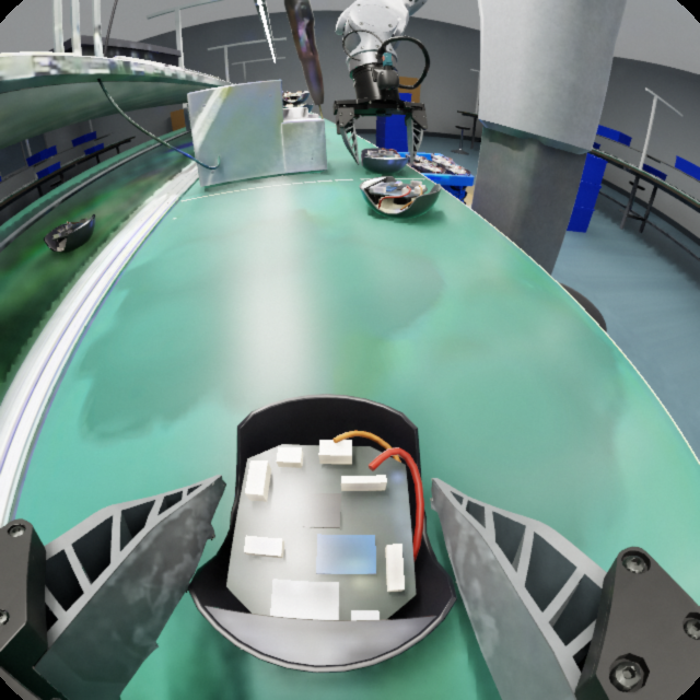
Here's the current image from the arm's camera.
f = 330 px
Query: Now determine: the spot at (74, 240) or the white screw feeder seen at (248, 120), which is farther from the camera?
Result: Farther: the white screw feeder seen at (248, 120)
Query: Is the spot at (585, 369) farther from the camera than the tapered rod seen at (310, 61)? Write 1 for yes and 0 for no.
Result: 0
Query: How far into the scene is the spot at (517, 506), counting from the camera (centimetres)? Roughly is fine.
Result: Looks like 11 centimetres.
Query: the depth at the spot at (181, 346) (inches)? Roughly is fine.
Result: 7 inches from the camera.
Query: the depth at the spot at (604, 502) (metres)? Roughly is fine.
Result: Maybe 0.10 metres.
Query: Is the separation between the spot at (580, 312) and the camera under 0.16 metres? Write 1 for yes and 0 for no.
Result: 0
